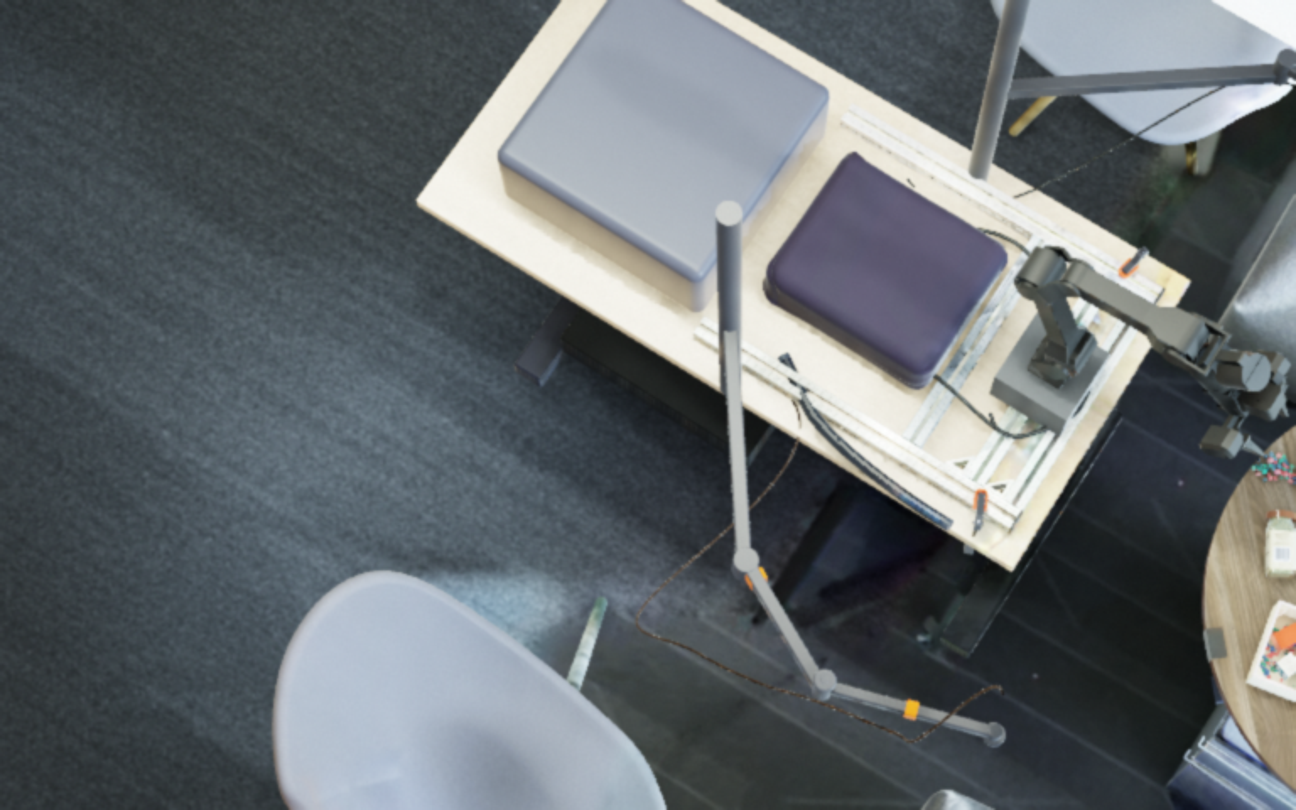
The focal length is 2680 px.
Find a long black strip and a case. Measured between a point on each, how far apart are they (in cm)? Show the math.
Long black strip: at (891, 486), depth ≈ 450.7 cm
Case: at (638, 88), depth ≈ 455.5 cm
Gap in the image plane ≈ 79.9 cm
Depth gap = 455.5 - 450.7 = 4.8 cm
Straight-line distance = sqrt(gap in the image plane^2 + depth gap^2) = sqrt(79.9^2 + 4.8^2) = 80.0 cm
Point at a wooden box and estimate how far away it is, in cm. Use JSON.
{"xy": [1278, 621], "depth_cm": 431.8}
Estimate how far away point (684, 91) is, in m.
4.552
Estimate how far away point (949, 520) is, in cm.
448.8
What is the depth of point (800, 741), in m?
5.347
